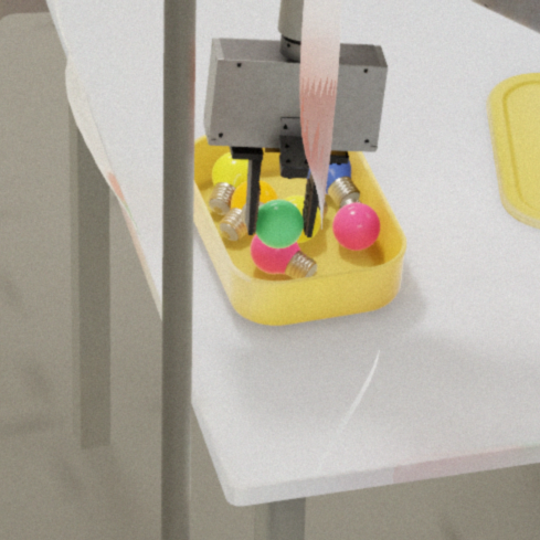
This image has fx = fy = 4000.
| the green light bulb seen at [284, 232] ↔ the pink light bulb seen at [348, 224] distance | 0.4 feet |
